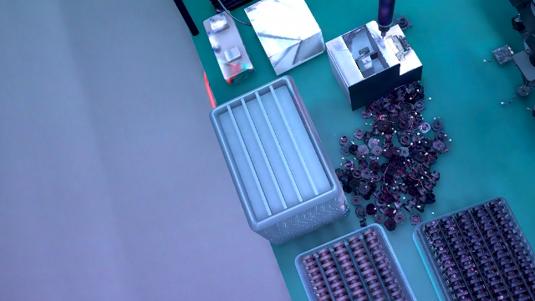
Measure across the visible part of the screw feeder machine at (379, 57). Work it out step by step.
True size ≈ 18.2 cm
Endpoints: (336, 78), (408, 44)
Apparent size = sqrt((408 - 336)^2 + (78 - 44)^2) = 80 px
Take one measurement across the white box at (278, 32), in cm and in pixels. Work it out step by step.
True size ≈ 14.4 cm
Endpoints: (260, 42), (313, 15)
Apparent size = sqrt((313 - 260)^2 + (42 - 15)^2) = 59 px
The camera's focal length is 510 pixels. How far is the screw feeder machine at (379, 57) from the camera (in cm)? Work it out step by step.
Distance from the camera = focal length * true size / apparent size = 510 * 18.2 / 80 = 116.0 cm
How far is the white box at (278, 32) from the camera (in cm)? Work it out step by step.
Distance from the camera = focal length * true size / apparent size = 510 * 14.4 / 59 = 124.5 cm
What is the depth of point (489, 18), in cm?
125.0
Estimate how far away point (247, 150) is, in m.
1.052
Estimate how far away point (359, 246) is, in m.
1.034
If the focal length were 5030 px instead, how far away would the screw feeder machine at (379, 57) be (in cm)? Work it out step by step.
Distance from the camera = focal length * true size / apparent size = 5030 * 18.2 / 80 = 1144.3 cm
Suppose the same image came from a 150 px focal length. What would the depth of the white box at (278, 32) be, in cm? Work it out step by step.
Distance from the camera = focal length * true size / apparent size = 150 * 14.4 / 59 = 36.6 cm
